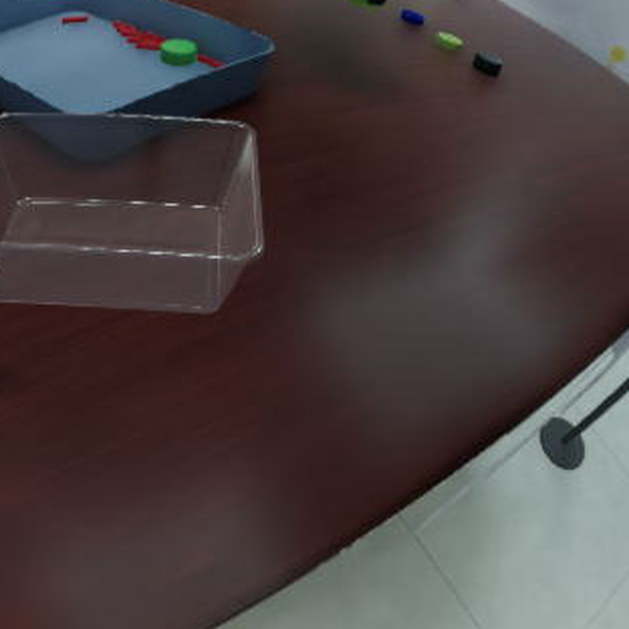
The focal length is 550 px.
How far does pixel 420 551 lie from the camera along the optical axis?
3.161ft

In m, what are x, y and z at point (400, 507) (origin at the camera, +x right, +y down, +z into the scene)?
(0.037, 0.078, 0.216)

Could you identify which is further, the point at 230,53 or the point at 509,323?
the point at 230,53

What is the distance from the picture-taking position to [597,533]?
3.534 feet

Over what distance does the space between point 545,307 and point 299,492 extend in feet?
0.656

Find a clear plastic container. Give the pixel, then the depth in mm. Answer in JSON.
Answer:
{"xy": [158, 180], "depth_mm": 290}

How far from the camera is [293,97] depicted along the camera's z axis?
41.4 centimetres

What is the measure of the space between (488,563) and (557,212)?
2.690ft

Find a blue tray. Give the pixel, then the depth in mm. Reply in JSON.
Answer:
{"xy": [77, 65], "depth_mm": 389}

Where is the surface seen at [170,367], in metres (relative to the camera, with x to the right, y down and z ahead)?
(-0.062, 0.023, 0.231)

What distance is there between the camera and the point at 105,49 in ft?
1.364

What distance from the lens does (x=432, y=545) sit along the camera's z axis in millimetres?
977

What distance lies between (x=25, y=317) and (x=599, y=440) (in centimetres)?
136.9

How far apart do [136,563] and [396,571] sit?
34.24 inches

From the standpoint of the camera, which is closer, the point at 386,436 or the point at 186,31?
the point at 386,436

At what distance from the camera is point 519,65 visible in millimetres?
625

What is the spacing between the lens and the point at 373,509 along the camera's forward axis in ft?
0.696

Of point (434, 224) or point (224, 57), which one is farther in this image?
point (224, 57)

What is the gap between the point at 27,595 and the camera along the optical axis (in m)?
0.155
